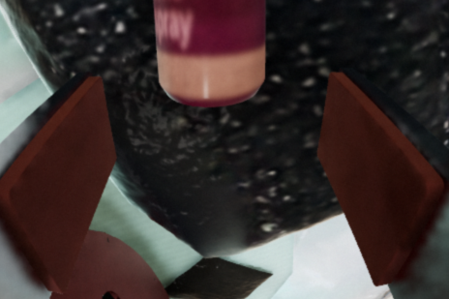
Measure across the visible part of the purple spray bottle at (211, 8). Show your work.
Real span ≈ 2.8 cm
Opposite edges: (154, 8), (264, 8)
Span in the image = 264 - 154 = 110 px
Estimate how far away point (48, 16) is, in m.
0.097
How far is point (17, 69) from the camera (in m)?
0.149
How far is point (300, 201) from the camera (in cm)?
13.5
